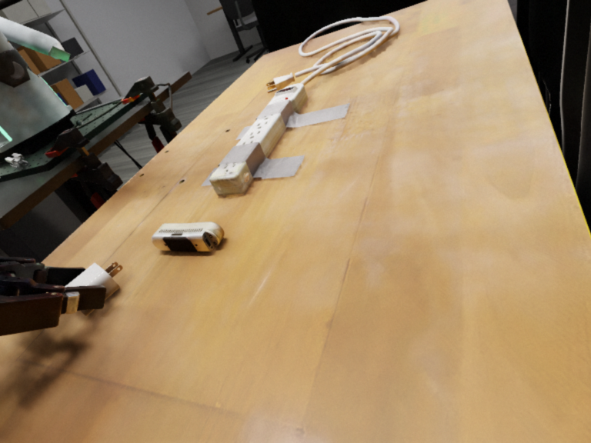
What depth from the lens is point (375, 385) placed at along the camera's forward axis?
20.5 centimetres

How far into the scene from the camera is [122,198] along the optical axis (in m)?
0.56

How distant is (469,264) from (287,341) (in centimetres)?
13.5

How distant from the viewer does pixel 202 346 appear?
0.27m

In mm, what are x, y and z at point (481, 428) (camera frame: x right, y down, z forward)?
(87, 98, 175)

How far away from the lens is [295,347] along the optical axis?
0.24m

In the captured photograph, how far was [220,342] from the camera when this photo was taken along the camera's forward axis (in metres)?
0.26

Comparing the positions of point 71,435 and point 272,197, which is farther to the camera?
point 272,197

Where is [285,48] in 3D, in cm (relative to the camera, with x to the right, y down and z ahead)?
(-3.1, -50.1, 102.1)

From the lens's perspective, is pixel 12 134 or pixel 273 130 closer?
pixel 273 130

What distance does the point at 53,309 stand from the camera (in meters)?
0.28

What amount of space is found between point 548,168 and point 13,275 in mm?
471

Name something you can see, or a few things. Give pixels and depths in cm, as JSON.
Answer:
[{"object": "white power strip", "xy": [242, 177], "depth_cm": 42.6}, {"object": "duct tape", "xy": [293, 118], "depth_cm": 55.1}]

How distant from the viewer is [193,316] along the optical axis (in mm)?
294

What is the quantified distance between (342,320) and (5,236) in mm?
1400

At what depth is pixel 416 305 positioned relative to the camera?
0.24m

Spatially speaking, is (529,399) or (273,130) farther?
(273,130)

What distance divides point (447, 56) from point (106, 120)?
618 mm
